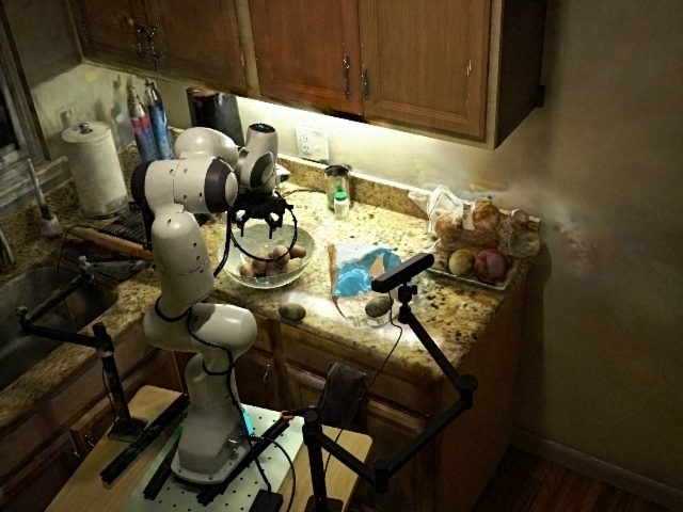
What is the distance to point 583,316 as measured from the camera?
2505mm

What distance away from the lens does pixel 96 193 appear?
269.6 cm

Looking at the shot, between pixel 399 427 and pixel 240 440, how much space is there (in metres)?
0.584

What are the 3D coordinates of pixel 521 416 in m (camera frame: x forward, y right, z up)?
(2.893, 0.660, -0.589)

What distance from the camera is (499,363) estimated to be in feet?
8.382

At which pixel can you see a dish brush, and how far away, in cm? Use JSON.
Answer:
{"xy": [50, 230], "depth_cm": 266.6}

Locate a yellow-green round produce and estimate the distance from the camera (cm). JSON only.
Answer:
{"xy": [462, 257], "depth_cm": 229.3}

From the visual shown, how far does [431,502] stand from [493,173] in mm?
1018

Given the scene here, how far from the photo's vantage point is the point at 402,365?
207.5 cm

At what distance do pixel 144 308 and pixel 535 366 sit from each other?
1333 mm

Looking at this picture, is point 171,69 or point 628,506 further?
point 628,506

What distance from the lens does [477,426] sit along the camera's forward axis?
2.525 m

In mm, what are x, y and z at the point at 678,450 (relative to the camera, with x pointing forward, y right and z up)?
(2582, 1103, -638)

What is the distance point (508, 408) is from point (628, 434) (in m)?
0.406

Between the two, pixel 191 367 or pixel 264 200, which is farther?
pixel 264 200

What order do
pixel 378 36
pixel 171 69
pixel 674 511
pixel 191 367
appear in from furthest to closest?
pixel 674 511, pixel 171 69, pixel 378 36, pixel 191 367

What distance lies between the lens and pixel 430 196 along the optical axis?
2.527 metres

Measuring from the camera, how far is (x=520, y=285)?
2.514 m

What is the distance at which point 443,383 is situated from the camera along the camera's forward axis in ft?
6.928
